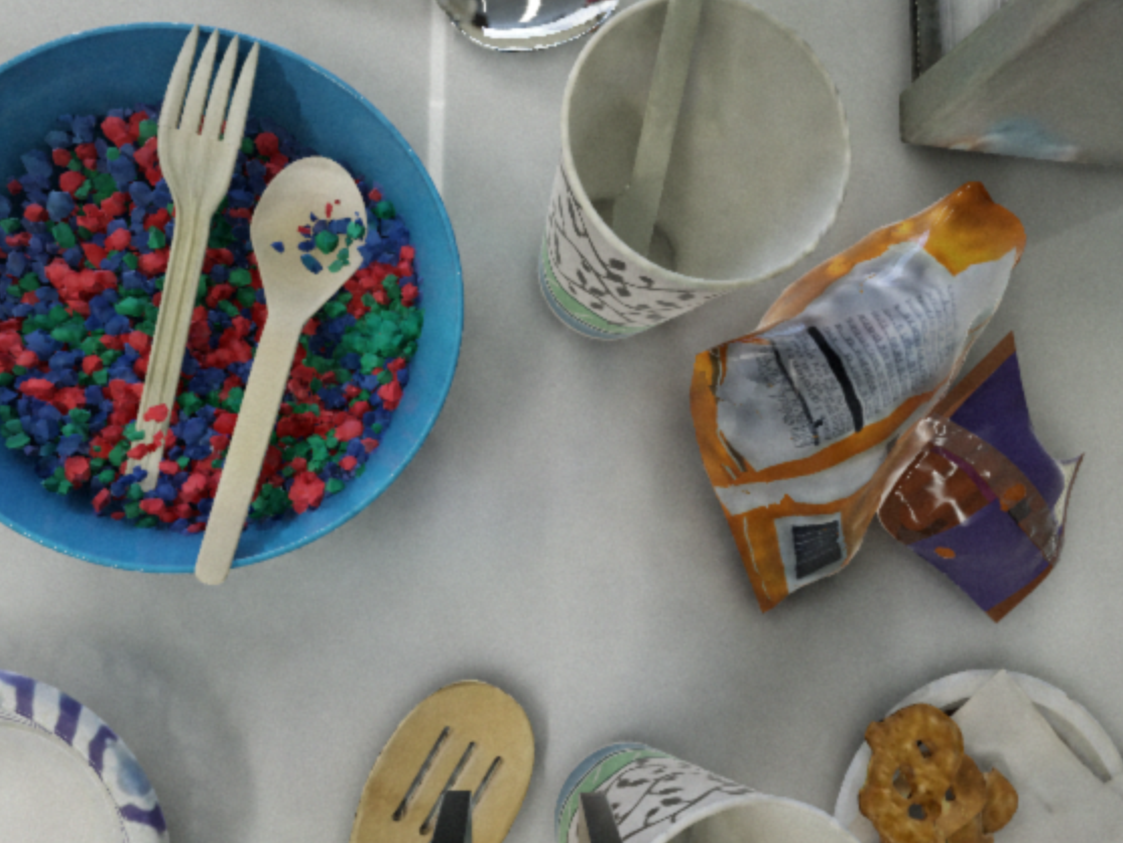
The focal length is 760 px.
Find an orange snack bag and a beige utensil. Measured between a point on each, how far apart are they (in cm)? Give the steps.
Orange snack bag: pixel (865, 386), depth ≈ 27.4 cm
Beige utensil: pixel (317, 188), depth ≈ 26.8 cm
Difference across the image ≈ 20.9 cm
Depth difference = 27.4 - 26.8 = 0.6 cm
Straight-line distance = √(difference across the image² + depth difference²) = √(20.9² + 0.6²) = 20.9 cm
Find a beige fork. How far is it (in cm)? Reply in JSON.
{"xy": [208, 172], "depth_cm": 24.0}
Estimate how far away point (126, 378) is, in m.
0.26
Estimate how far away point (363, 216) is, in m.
0.27
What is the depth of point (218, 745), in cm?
29.2
